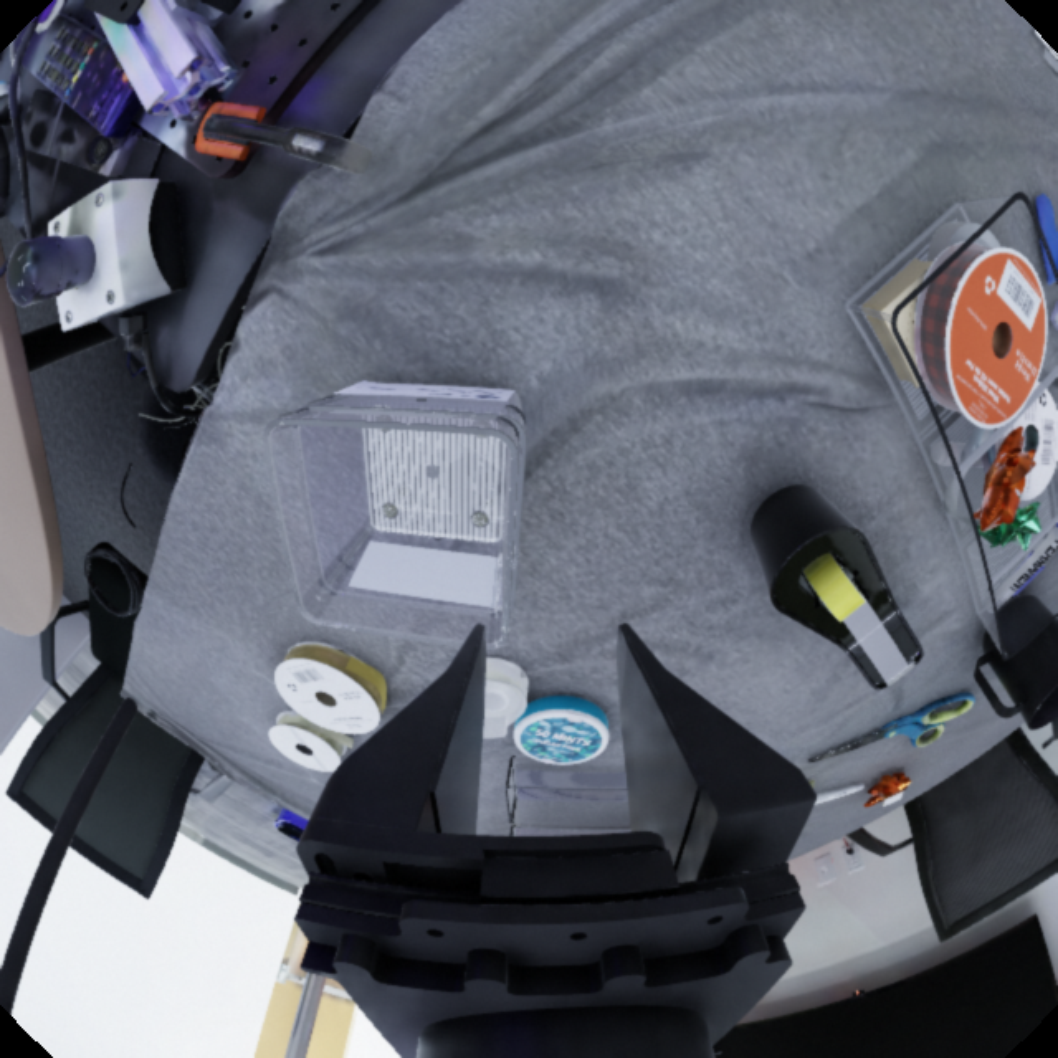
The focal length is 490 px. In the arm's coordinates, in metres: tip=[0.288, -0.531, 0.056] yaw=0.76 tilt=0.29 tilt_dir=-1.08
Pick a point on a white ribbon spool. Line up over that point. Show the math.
White ribbon spool: pixel (308, 681)
Spot straight below the gripper: (562, 454)
Gap right in the picture ≈ -0.201 m
Gap up in the picture ≈ -0.194 m
Picture right, in the arm's axes = (cos(yaw), sin(yaw)) = (cos(0.76), sin(0.76)) = (0.725, 0.689)
Picture up, in the arm's axes = (-sin(yaw), cos(yaw)) = (-0.689, 0.725)
Move = gap right × picture right + gap up × picture up = -0.201 × (0.725, 0.689) + (-0.194) × (-0.689, 0.725) = (-0.012, -0.279) m
Goal = tip + move = (0.288, -0.531) + (-0.012, -0.279) = (0.276, -0.810) m
Distance to move = √((-0.012)² + (-0.279)²) = 0.279 m
Lined up before the move (within 0.02 m)? 0.279 ≥ 0.02, so no
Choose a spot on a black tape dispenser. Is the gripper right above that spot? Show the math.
Black tape dispenser: pixel (789, 533)
Spot straight below the gripper: (562, 454)
Gap right in the picture ≈ 0.118 m
Gap up in the picture ≈ -0.015 m
Picture right, in the arm's axes = (cos(yaw), sin(yaw)) = (cos(0.76), sin(0.76)) = (0.725, 0.689)
Picture up, in the arm's axes = (-sin(yaw), cos(yaw)) = (-0.689, 0.725)
Move = gap right × picture right + gap up × picture up = 0.118 × (0.725, 0.689) + (-0.015) × (-0.689, 0.725) = (0.096, 0.070) m
Goal = tip + move = (0.288, -0.531) + (0.096, 0.070) = (0.384, -0.461) m
Distance to move = √(0.096² + 0.070²) = 0.119 m
Lined up (within 0.02 m)? 0.119 ≥ 0.02, so no
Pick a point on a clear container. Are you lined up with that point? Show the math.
Clear container: pixel (343, 509)
Spot straight below the gripper: (562, 454)
Gap right in the picture ≈ -0.109 m
Gap up in the picture ≈ -0.010 m
Picture right, in the arm's axes = (cos(yaw), sin(yaw)) = (cos(0.76), sin(0.76)) = (0.725, 0.689)
Picture up, in the arm's axes = (-sin(yaw), cos(yaw)) = (-0.689, 0.725)
Move = gap right × picture right + gap up × picture up = -0.109 × (0.725, 0.689) + (-0.010) × (-0.689, 0.725) = (-0.072, -0.082) m
Goal = tip + move = (0.288, -0.531) + (-0.072, -0.082) = (0.216, -0.613) m
Distance to move = √((-0.072)² + (-0.082)²) = 0.109 m
Lined up (within 0.02 m)? 0.109 ≥ 0.02, so no
